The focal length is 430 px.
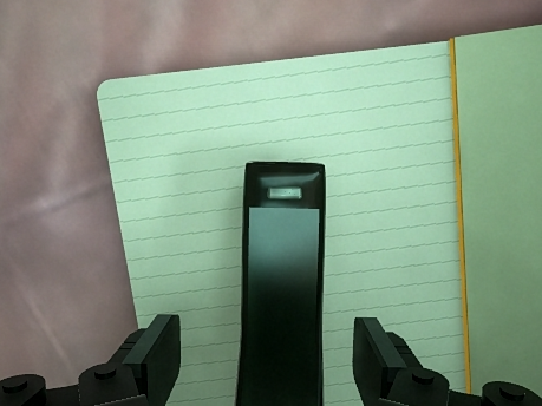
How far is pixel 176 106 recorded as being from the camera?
16.8 cm

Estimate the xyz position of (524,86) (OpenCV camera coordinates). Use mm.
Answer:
(93, -43, 160)

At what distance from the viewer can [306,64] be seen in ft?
0.542

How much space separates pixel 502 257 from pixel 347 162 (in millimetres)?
72

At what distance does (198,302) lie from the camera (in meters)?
0.178

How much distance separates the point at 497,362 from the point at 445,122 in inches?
3.95

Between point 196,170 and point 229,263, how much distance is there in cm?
4.0

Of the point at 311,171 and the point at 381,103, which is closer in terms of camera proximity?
the point at 311,171

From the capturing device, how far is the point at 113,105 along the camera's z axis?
168mm

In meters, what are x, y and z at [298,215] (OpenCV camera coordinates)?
(0.008, 0.004, 0.134)

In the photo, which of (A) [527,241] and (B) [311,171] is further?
(A) [527,241]

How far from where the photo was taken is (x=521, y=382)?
0.176 m

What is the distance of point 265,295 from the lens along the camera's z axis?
131mm

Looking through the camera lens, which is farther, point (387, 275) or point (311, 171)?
point (387, 275)

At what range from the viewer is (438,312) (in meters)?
0.177

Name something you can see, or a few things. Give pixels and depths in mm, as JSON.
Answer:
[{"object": "black desk stapler", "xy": [287, 298], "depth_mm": 131}]

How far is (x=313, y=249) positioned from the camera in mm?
132

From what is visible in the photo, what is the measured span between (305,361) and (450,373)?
86 millimetres
